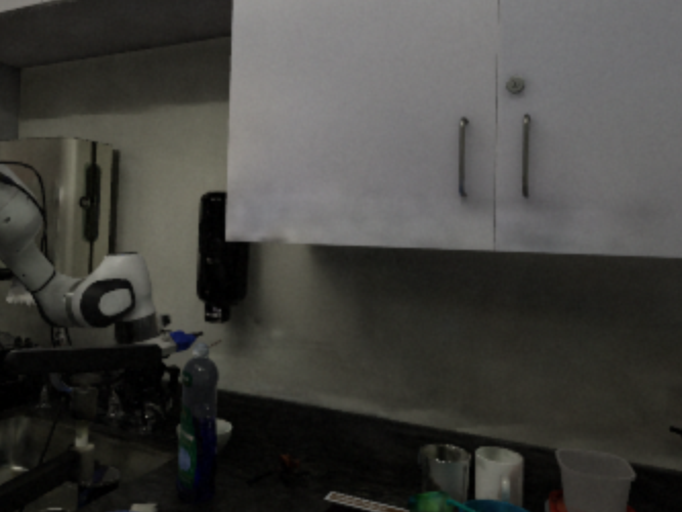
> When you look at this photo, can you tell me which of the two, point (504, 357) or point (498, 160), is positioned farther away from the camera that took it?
point (504, 357)
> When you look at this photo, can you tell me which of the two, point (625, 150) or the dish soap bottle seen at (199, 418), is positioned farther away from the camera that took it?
the dish soap bottle seen at (199, 418)
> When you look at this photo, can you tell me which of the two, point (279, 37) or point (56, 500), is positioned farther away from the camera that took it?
point (56, 500)
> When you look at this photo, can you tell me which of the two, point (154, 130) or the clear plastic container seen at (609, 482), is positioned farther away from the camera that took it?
point (154, 130)
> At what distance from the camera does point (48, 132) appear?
approximately 1561 millimeters
